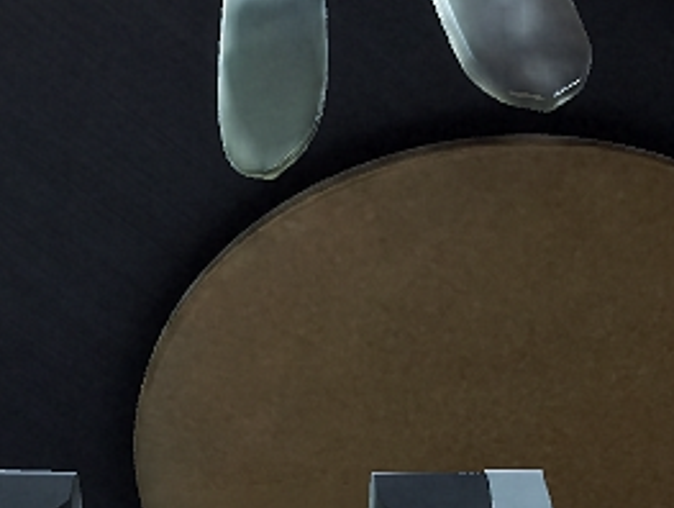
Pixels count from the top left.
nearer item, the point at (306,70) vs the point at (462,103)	point at (306,70)
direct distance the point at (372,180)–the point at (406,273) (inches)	1
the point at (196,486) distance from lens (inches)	15
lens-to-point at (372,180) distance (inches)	13
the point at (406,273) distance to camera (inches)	14
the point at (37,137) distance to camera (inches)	13
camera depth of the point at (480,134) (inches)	13
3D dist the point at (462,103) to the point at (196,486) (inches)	5
